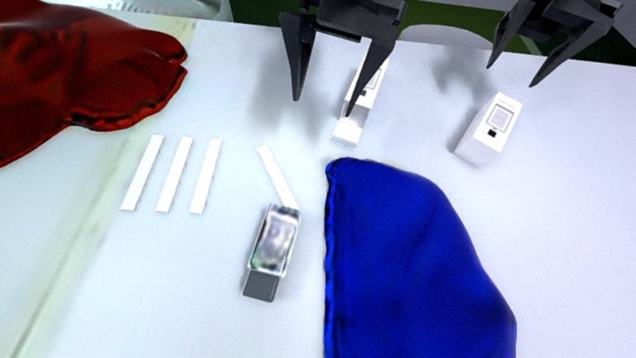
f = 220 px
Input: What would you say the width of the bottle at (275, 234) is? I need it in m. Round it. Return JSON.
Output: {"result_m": 0.04}
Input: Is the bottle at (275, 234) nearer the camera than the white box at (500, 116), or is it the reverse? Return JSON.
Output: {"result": "bottle"}
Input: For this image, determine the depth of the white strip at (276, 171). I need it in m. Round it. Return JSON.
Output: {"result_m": 0.30}
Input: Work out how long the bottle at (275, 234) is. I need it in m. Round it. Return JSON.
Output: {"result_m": 0.07}
